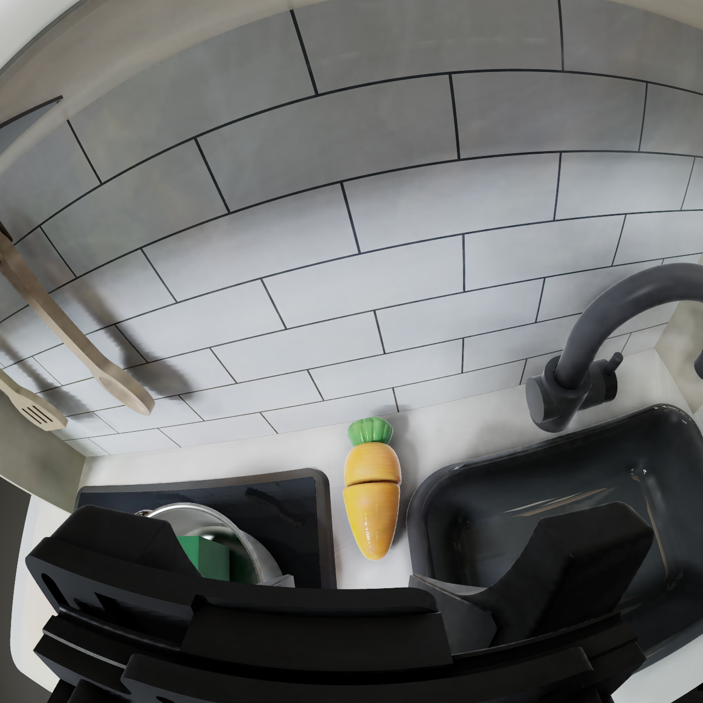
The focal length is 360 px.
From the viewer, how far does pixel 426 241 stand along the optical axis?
15.8cm

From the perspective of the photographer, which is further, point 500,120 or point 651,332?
point 651,332

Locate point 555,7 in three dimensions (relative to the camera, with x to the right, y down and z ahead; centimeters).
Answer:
(7.5, -12.7, 7.3)

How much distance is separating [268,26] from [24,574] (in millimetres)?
509

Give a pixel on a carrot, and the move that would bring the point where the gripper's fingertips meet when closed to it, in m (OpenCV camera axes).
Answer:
(381, 510), offset (0.018, -0.009, 0.061)

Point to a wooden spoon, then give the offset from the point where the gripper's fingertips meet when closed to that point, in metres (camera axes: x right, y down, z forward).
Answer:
(121, 382), offset (-0.132, -0.084, 0.041)

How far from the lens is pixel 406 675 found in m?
0.03

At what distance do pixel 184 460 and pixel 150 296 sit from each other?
17.6 centimetres

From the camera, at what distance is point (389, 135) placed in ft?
0.39

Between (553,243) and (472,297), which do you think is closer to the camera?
(553,243)

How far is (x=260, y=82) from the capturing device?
99mm

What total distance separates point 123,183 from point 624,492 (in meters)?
0.40

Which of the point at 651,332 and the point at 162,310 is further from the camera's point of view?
the point at 651,332

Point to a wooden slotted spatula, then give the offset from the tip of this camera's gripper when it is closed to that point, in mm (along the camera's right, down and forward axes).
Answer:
(42, 416), offset (-247, -50, 74)

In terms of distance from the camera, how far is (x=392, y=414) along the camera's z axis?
271 millimetres

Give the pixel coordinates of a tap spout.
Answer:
(638, 295)

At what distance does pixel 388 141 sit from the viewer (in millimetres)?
121

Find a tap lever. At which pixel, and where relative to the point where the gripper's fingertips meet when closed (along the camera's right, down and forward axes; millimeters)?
[608, 367], offset (170, -91, 61)

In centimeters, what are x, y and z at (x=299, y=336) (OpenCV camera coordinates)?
(-2.9, -0.8, 20.0)

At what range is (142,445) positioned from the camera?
29.0cm

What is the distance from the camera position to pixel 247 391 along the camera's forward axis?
0.775 ft

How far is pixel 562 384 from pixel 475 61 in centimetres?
18.4
